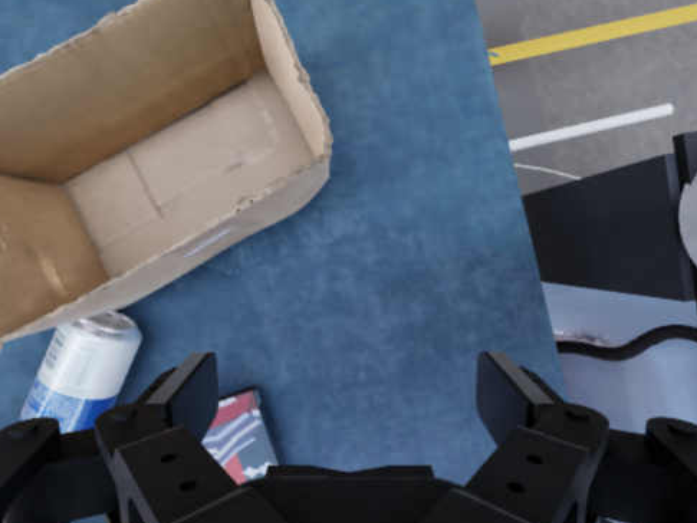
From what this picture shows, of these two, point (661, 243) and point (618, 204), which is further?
point (618, 204)

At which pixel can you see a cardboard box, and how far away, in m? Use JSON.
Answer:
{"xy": [102, 135], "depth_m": 0.339}

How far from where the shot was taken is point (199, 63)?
1.053 ft

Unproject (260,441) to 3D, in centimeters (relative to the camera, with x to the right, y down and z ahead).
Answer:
(-7.8, 16.0, 38.1)

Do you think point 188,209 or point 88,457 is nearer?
point 88,457

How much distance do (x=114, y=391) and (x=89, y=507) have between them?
0.993ft

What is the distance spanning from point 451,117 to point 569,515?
37.6 cm

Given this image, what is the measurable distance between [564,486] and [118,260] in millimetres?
402

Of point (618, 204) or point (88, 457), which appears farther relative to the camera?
point (618, 204)

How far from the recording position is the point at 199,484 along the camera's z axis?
0.066 meters

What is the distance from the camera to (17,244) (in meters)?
0.294

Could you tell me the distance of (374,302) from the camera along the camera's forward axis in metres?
0.402

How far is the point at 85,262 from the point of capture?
1.187ft

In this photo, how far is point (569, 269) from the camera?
604mm

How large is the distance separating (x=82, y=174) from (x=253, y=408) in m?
0.262

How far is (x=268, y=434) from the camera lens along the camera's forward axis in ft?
1.252

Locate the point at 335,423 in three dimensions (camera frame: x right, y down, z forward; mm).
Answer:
(-13, 150, 402)

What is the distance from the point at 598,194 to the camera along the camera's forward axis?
0.517 m
